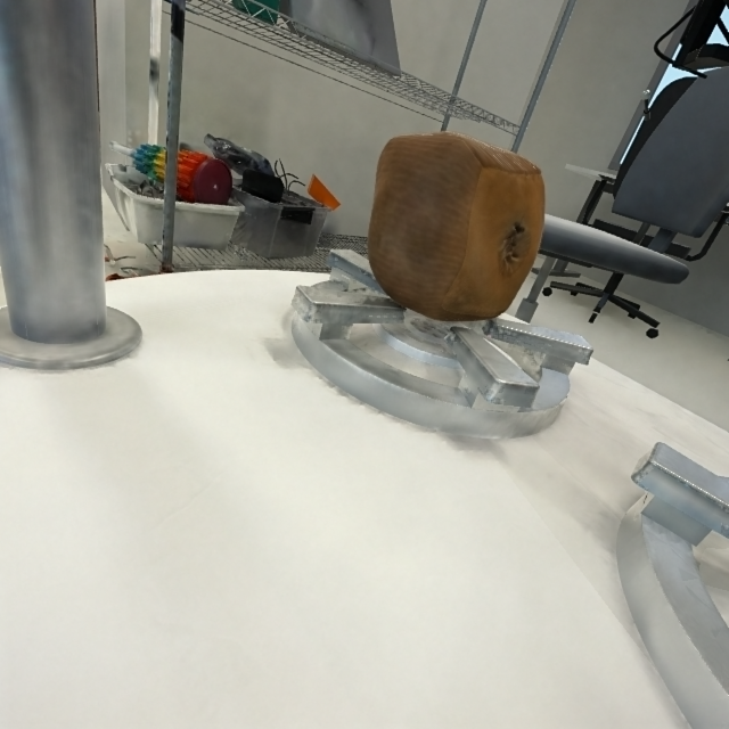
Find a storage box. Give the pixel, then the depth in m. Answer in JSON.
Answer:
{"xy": [281, 229], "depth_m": 1.222}

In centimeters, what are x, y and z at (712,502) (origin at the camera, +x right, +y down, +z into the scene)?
(8.8, 3.5, 10.6)

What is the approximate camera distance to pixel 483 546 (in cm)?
10.6

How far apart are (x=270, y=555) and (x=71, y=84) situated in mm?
119

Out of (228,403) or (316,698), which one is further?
(228,403)

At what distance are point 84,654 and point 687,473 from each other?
0.458 ft

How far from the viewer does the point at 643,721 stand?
7.9cm

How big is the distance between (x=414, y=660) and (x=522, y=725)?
0.021m

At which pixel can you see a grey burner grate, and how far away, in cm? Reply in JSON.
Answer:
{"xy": [513, 400], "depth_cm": 13.6}

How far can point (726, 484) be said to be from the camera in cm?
11.3

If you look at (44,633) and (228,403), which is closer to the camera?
(44,633)

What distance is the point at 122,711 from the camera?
2.40 inches

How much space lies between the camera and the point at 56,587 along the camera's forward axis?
0.073m

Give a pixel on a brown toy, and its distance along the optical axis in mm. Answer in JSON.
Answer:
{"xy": [457, 204], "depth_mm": 146}

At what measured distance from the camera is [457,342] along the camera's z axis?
16.3 centimetres

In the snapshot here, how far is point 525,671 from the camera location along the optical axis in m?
0.081

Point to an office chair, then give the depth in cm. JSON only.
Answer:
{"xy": [669, 191], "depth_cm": 114.6}

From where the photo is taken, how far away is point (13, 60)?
9.2 cm

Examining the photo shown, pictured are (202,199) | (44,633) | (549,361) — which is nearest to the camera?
(44,633)

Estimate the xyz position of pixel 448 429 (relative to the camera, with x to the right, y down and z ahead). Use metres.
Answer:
(0.029, 0.023, 0.146)

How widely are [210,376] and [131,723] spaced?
94mm
